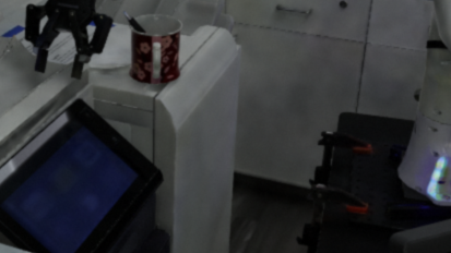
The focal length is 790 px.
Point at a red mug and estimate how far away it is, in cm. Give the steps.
Pixel: (163, 68)
Opposite edges: (131, 49), (180, 49)
Apparent span = 180 - 131 = 49 px
Physical span ≈ 8.4 cm
Depth = focal length × physical span / apparent span = 790 × 8.4 / 49 = 135.4 cm
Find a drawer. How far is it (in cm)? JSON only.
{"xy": [325, 14], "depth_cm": 240.3}
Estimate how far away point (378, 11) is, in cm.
233.7
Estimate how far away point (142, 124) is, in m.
1.364
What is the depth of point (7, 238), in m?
1.020
